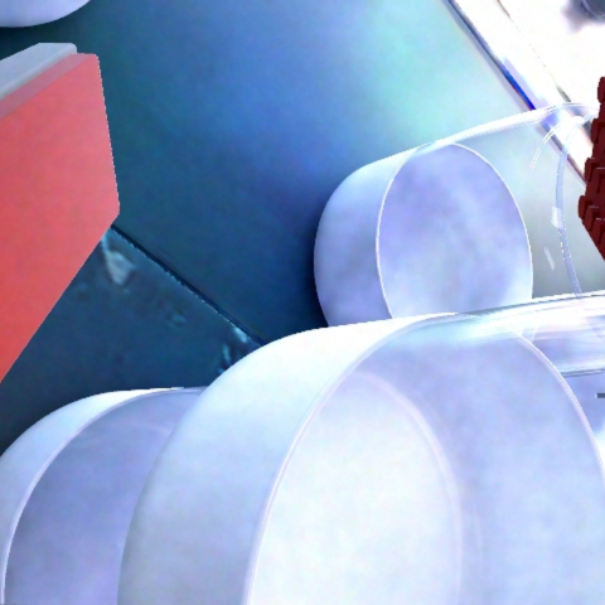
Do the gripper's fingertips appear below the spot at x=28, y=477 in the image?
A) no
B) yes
A
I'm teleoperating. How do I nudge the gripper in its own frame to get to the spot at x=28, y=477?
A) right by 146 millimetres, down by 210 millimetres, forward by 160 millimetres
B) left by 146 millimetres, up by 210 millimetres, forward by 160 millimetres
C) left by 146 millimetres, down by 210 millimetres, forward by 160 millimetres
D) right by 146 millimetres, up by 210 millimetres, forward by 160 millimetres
C
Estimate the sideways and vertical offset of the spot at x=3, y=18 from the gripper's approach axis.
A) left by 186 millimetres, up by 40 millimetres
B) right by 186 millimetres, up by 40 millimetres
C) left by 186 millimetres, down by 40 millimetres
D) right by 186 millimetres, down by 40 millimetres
C
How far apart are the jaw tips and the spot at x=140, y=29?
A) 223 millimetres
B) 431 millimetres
B
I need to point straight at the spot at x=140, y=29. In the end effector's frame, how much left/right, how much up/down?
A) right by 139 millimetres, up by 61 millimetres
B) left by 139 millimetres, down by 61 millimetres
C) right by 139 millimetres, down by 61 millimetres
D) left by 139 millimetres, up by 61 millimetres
B
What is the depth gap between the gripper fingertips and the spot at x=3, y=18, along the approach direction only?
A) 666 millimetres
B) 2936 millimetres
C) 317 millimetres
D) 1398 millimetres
C
